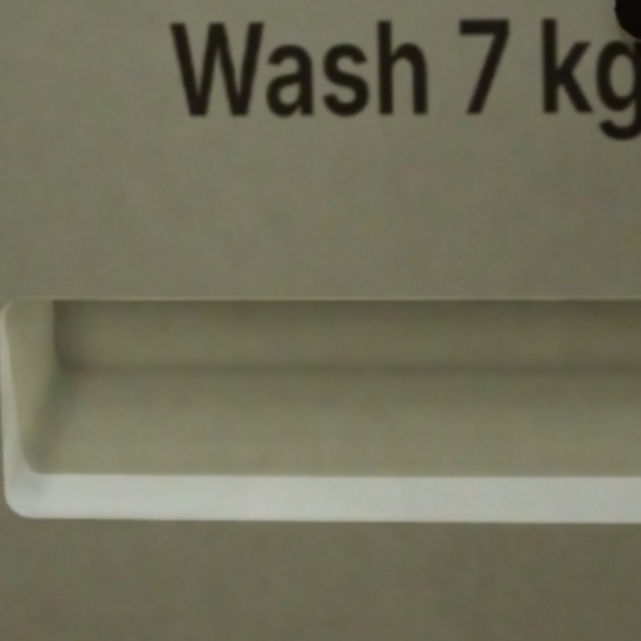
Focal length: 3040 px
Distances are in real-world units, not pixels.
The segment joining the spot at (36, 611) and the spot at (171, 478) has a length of 0.03 m.
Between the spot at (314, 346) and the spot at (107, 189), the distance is 0.05 m.
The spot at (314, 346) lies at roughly 0.46 m from the camera.
